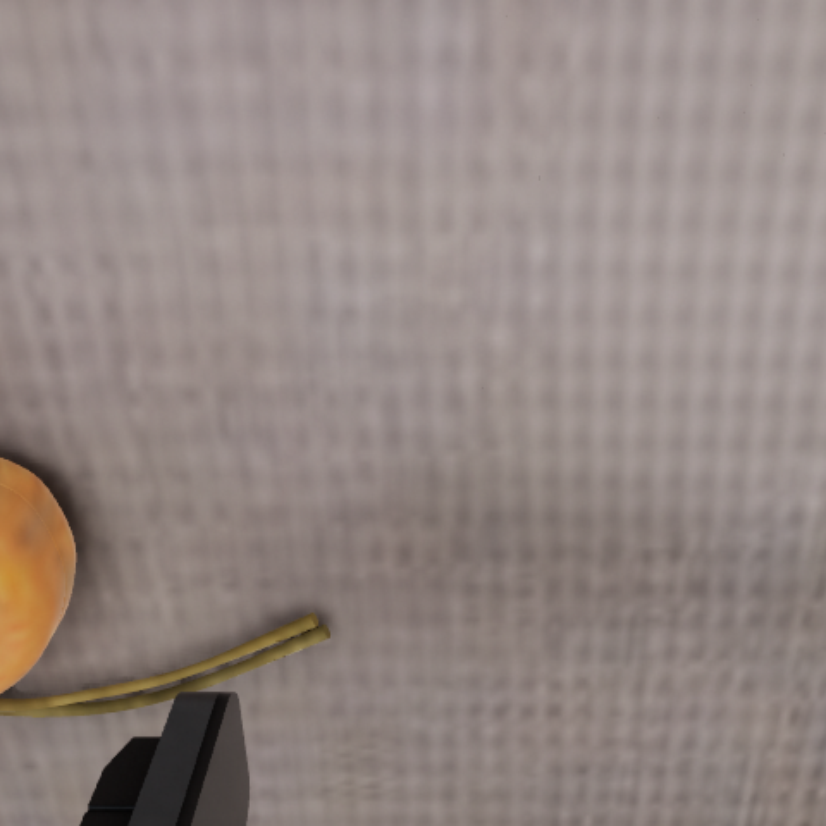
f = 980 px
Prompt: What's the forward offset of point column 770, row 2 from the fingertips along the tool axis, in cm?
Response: Approximately 12.0cm.

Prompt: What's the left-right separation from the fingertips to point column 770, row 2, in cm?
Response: 5.3cm to the right.

